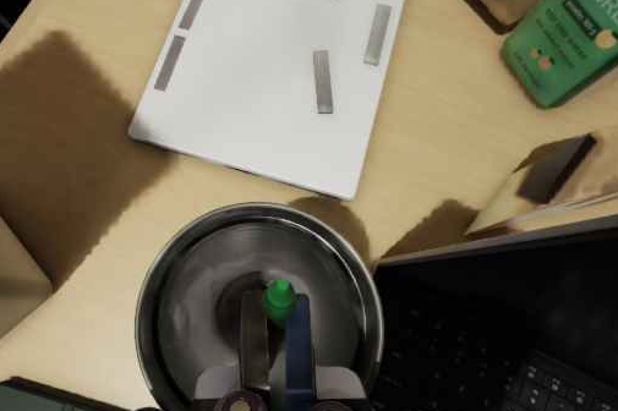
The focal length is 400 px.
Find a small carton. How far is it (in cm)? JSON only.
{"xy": [601, 157], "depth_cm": 24.6}
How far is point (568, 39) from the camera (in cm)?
29.6
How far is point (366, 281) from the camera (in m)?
0.132
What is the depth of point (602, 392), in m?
0.281
